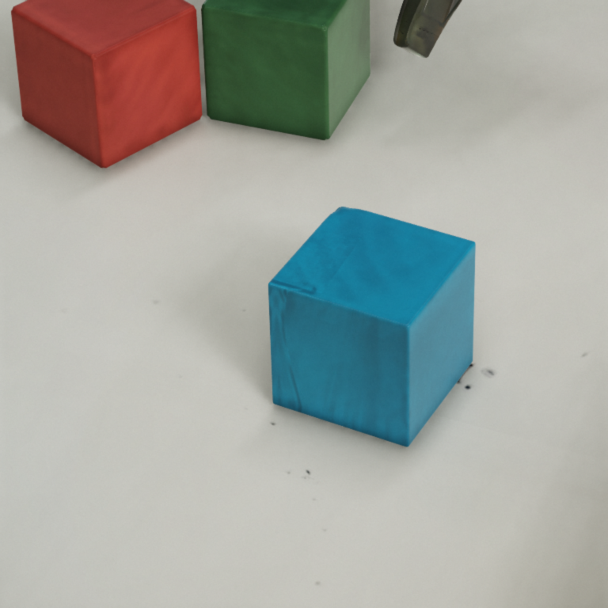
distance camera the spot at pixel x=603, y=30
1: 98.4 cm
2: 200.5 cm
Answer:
1
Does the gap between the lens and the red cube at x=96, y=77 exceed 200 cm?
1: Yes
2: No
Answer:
2
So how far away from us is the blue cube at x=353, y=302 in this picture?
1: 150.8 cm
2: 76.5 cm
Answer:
2
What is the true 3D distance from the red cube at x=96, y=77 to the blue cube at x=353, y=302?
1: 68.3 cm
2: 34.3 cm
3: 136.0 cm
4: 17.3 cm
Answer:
4
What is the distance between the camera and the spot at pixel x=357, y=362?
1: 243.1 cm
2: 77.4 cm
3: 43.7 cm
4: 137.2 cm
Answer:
2
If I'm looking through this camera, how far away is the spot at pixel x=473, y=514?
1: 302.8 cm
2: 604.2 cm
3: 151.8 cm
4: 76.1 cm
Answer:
4
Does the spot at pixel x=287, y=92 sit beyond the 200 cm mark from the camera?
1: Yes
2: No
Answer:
2
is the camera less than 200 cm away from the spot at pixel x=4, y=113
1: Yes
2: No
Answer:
1
